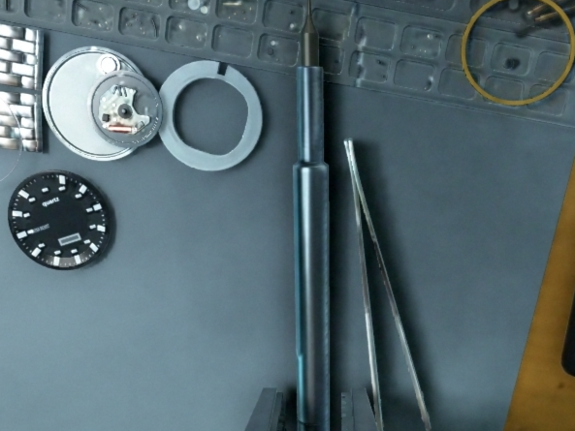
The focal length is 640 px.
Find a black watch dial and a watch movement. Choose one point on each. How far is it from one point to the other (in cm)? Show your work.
Black watch dial: pixel (69, 229), depth ~ 20.3 cm
Watch movement: pixel (137, 119), depth ~ 19.1 cm
Offset in the image plane ~ 4.0 cm
Depth offset = 20.3 - 19.1 = 1.2 cm
Distance = sqrt(offset in the image plane**2 + depth offset**2) = sqrt(4.0**2 + 1.2**2) = 4.2 cm
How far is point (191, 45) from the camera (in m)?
0.190
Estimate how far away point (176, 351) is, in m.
0.217
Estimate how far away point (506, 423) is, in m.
0.226
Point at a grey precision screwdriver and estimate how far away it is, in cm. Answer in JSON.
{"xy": [317, 297], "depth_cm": 20.0}
